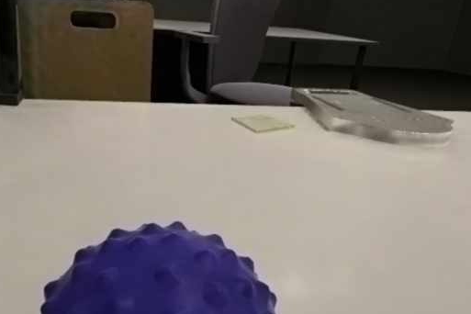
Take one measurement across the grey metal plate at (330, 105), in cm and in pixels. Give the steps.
True span ≈ 26.5 cm
Edges: (292, 99), (451, 134)
Apparent span = √((451 − 292)² + (134 − 99)²) = 163 px
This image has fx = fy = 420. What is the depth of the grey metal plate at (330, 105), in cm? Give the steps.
Depth = focal length × true span ÷ apparent span = 420 × 26.5 ÷ 163 = 68.3 cm
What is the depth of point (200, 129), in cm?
55.0
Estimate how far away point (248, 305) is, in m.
0.123
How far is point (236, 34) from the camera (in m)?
1.896
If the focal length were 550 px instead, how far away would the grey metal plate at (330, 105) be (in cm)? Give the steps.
Depth = focal length × true span ÷ apparent span = 550 × 26.5 ÷ 163 = 89.4 cm
